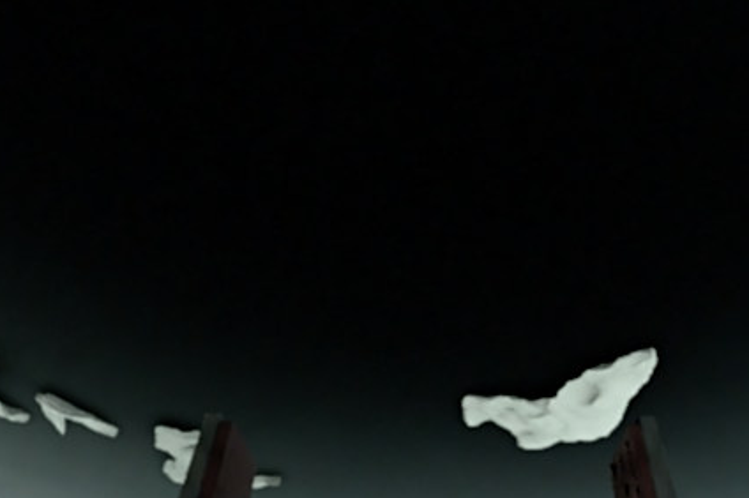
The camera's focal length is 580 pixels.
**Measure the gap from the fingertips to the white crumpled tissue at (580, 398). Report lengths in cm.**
13 cm

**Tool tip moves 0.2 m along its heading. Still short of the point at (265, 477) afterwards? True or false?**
false

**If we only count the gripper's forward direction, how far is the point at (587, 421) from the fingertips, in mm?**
80 mm

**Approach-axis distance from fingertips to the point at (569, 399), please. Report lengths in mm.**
80 mm

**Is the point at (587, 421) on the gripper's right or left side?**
right

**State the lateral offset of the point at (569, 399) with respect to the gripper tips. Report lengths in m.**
right by 0.05 m

